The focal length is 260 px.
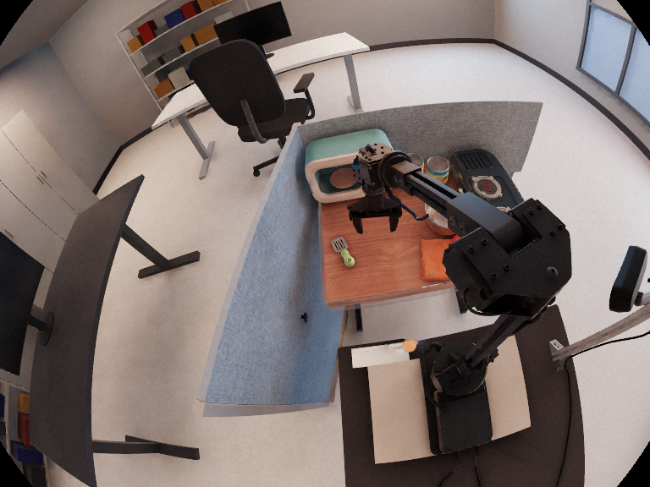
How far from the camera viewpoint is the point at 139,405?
1176 millimetres

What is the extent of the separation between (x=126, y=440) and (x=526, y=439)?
6.689 feet

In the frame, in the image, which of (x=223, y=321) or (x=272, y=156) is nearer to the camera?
(x=223, y=321)

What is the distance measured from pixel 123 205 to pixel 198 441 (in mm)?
1325

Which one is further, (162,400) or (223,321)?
(162,400)

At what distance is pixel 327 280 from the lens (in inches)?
23.82

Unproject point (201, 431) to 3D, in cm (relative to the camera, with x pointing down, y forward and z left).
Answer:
(102.0, 105.3, 66.7)

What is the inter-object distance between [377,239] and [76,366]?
1.178 meters

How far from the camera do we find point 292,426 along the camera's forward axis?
1018 millimetres

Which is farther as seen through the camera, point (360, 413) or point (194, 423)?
point (194, 423)

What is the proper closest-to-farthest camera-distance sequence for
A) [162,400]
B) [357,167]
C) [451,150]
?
[357,167]
[451,150]
[162,400]

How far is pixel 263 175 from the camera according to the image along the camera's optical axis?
2.047m

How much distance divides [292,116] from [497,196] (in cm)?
138.5

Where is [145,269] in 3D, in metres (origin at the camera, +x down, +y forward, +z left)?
(0.207, 1.755, 1.433)

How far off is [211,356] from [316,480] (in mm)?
1035

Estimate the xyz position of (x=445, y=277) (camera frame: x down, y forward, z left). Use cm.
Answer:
(7.5, 53.0, -26.4)

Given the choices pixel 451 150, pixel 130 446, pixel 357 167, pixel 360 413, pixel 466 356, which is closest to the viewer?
pixel 466 356

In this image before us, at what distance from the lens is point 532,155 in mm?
1556

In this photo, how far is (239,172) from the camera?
216.3 centimetres

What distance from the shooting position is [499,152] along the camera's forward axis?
70.2cm

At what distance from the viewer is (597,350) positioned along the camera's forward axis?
0.766m

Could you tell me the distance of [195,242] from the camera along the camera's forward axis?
71.50 inches

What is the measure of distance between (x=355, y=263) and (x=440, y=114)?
467mm
